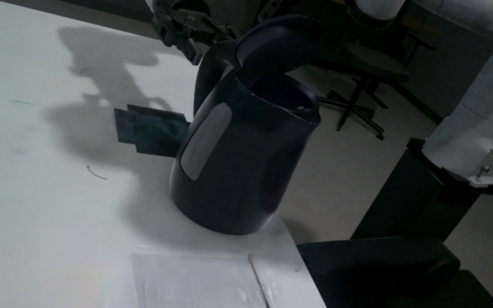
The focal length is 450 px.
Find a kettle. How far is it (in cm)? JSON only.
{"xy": [217, 172], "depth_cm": 54.4}
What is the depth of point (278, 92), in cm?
62.5
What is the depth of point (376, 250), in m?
1.01
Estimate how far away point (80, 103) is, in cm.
73.4
